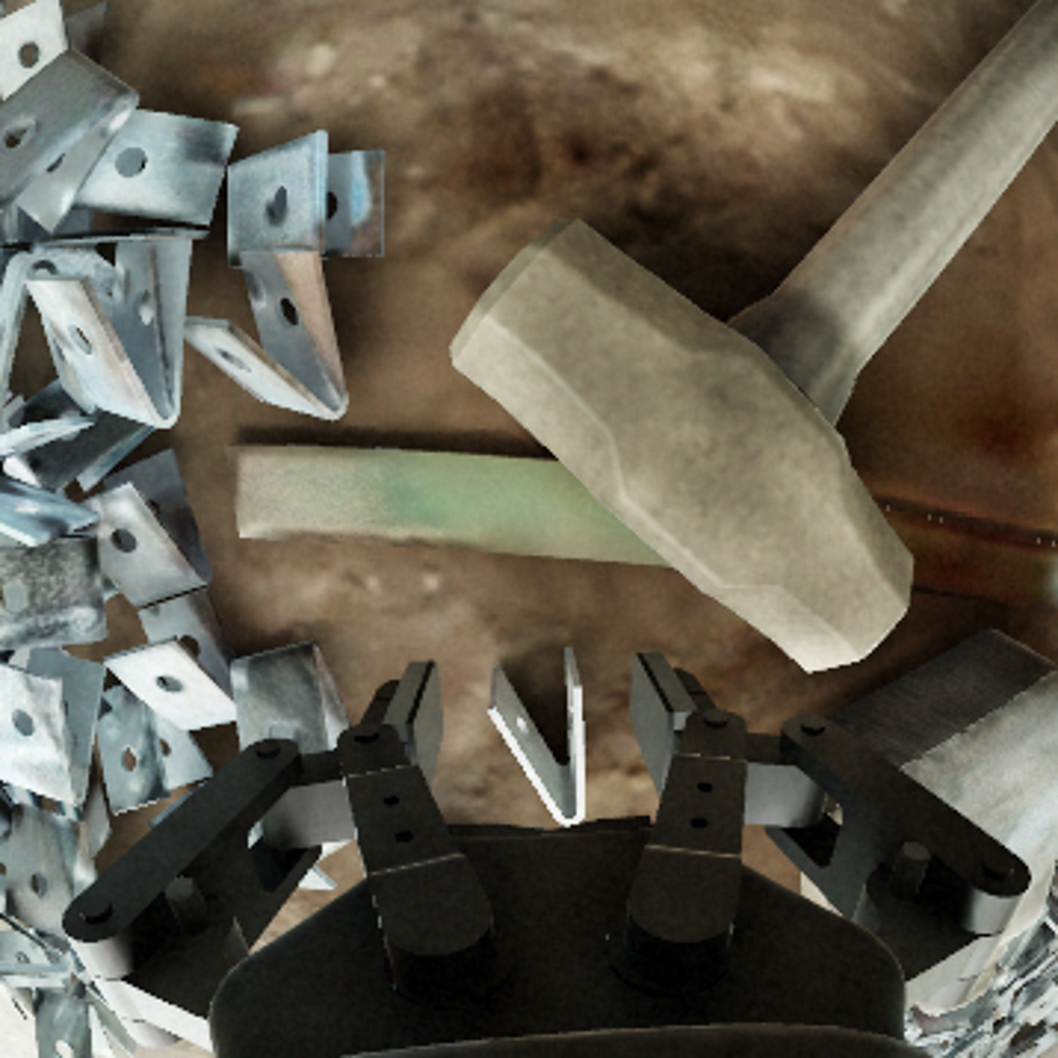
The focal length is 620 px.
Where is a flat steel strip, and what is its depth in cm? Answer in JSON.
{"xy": [453, 486], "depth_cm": 16.0}
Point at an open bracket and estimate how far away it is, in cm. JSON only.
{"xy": [51, 758], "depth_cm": 13.1}
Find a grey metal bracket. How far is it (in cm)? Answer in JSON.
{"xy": [562, 799], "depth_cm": 17.2}
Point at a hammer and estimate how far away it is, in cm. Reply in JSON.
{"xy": [630, 382], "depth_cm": 10.8}
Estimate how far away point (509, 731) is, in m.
0.155
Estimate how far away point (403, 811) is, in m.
0.082
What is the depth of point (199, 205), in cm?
12.3
